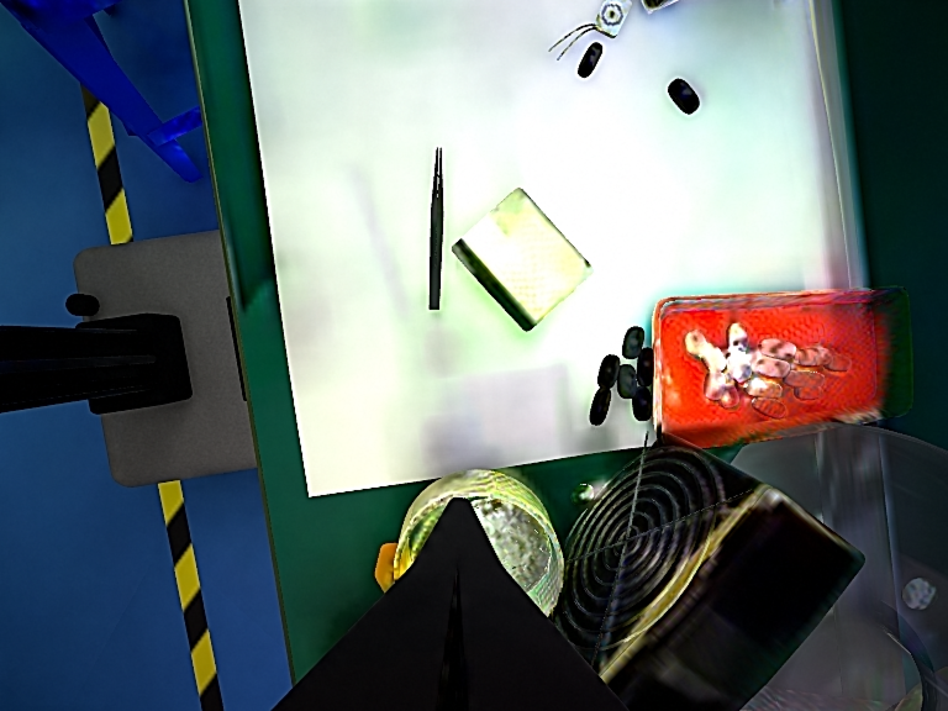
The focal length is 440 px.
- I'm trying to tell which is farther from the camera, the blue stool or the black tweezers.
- The blue stool
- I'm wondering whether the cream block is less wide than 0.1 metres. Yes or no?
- Yes
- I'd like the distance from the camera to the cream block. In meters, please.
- Roughly 0.244 metres
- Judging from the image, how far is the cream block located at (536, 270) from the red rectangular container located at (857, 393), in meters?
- Roughly 0.214 metres
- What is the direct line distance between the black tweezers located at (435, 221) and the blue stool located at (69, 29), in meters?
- Roughly 0.779 metres
